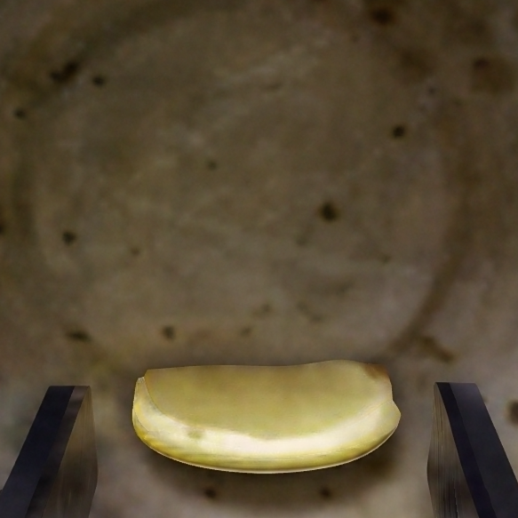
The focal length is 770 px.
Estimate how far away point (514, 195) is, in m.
0.149
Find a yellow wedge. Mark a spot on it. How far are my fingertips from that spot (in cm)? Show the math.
Where the fingertips would meet: at (263, 410), depth ≈ 14.5 cm
Yellow wedge: at (291, 421), depth ≈ 15.4 cm
Forward = object depth - fingertip depth = 15.4 - 14.5 = 0.9 cm
Right of the fingertips ≈ 0.6 cm
Down from the fingertips ≈ 0.5 cm
Distance = √(forward² + right² + down²) = √(0.9² + 0.6² + 0.5²) = 1.2 cm
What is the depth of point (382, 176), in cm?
14.7
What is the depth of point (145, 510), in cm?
16.5
